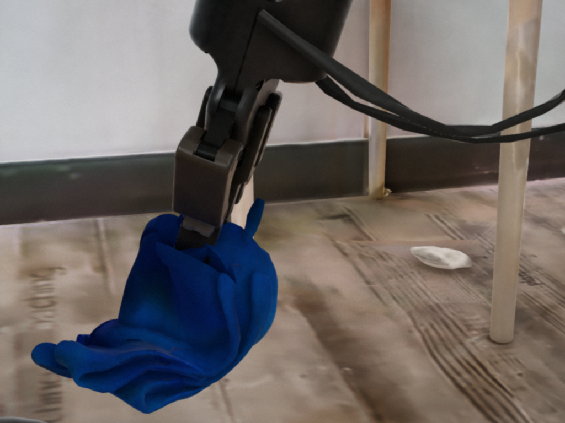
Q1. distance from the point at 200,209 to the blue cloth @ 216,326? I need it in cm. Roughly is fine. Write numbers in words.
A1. eight centimetres

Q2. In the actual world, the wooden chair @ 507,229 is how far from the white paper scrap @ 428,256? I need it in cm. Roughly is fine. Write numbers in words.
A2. twenty-two centimetres

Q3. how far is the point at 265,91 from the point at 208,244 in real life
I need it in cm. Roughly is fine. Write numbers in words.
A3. nine centimetres

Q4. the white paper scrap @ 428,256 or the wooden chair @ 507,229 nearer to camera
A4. the wooden chair

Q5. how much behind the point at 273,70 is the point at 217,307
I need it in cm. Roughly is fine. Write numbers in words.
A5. six centimetres

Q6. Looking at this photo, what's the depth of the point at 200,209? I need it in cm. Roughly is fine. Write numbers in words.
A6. forty-three centimetres

